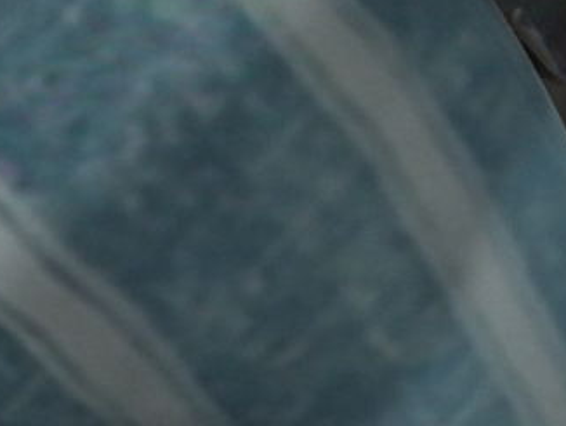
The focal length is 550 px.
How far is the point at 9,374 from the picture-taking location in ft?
0.326

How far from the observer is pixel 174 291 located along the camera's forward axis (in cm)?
10.6

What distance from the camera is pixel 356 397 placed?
0.389 feet

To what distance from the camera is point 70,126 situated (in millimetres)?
98

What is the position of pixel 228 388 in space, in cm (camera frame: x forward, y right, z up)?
(11.1, -1.1, -3.6)

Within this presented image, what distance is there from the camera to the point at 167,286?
10.6 centimetres

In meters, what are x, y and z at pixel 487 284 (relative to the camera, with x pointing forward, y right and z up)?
(0.124, 0.048, -0.015)

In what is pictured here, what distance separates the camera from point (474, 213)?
121 millimetres

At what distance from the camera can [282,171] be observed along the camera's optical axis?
0.357ft

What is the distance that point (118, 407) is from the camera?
0.106 meters

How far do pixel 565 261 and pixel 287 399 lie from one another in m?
0.079

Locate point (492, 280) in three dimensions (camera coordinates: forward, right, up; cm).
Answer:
(12.4, 5.0, -1.4)

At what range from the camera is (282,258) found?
0.111 metres
